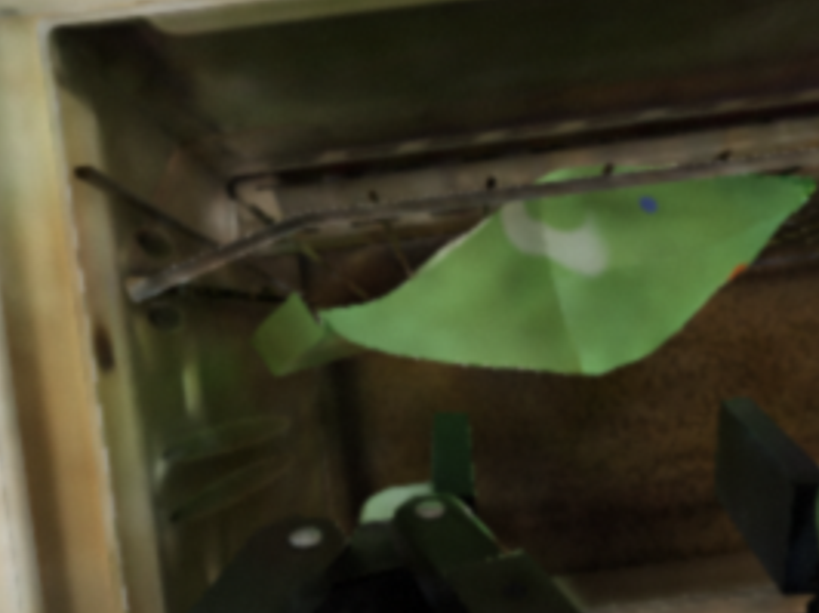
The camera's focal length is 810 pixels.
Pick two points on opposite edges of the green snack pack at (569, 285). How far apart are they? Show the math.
True size ≈ 9.6 cm
Edges: (261, 323), (750, 264)
Size in pixels = sqrt((750 - 261)^2 + (323 - 264)^2) = 493 px
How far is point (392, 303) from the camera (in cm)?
13.9
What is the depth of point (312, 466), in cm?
30.5
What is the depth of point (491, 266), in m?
0.14
